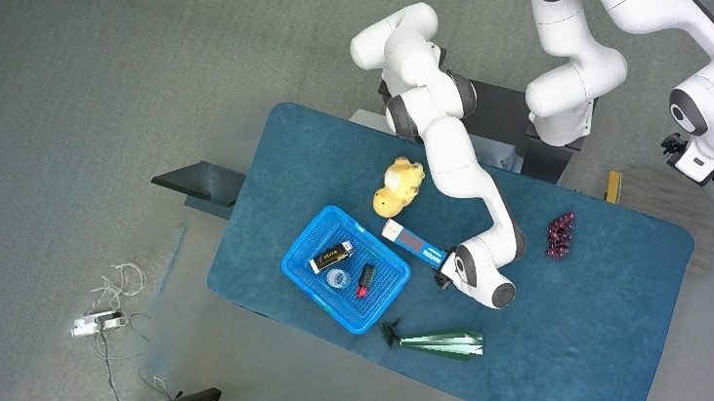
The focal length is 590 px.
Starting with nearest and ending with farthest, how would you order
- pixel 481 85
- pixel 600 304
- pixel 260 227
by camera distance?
1. pixel 600 304
2. pixel 260 227
3. pixel 481 85

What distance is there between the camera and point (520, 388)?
5.634 ft

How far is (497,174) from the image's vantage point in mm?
1849

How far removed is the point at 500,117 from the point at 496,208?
1.219m

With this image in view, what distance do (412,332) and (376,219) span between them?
1.231 feet

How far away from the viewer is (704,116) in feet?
3.881

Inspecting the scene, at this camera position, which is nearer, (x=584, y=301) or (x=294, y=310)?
(x=584, y=301)

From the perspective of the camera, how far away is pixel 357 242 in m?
1.896

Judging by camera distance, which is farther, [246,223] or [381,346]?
[246,223]

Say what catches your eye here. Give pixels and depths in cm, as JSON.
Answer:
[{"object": "green spray bottle", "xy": [447, 342], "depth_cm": 171.9}, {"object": "grapes", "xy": [552, 253], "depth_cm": 172.0}, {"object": "yellow plush toy", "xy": [392, 200], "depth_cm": 180.8}, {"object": "dark block", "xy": [364, 286], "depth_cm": 182.8}, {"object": "snack bar", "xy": [335, 258], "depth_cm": 186.1}, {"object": "blue basket", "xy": [293, 264], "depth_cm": 186.9}]

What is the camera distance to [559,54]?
1.421 metres

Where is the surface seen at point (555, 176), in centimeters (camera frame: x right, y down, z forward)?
(72.2, -8.9, 214.3)

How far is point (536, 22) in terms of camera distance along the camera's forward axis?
1.414 meters

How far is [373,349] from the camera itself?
182.5 centimetres

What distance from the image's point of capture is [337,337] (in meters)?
1.855

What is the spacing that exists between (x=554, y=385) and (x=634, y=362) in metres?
0.231

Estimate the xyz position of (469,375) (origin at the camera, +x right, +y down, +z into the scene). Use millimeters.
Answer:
(336, 523, 1753)

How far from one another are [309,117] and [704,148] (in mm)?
1199
